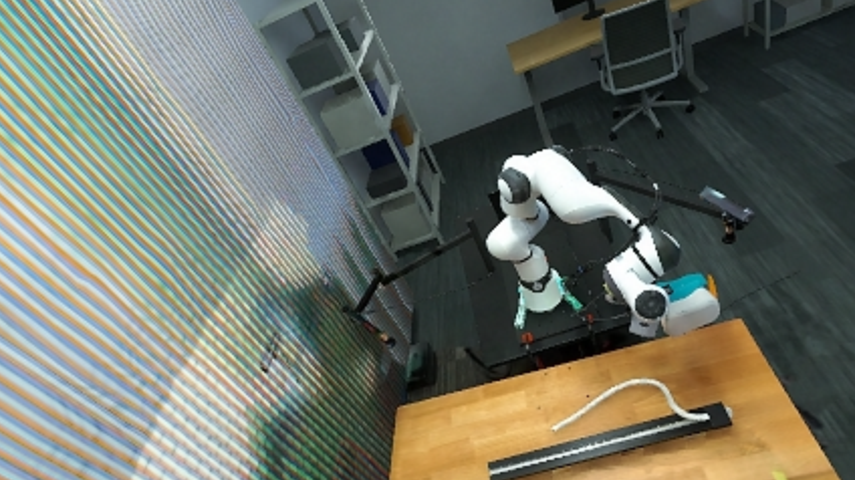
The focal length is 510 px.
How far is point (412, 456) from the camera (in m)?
1.687
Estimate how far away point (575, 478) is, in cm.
143.0
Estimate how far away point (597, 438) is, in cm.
143.0
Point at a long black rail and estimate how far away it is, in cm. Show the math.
Pixel: (585, 450)
Edges: (490, 476), (731, 413)
Span in the image = sqrt((731 - 490)^2 + (476 - 413)^2) = 249 px
Real span ≈ 67.6 cm
Distance = focal length * real span / span in the image = 510 * 67.6 / 249 = 138.5 cm
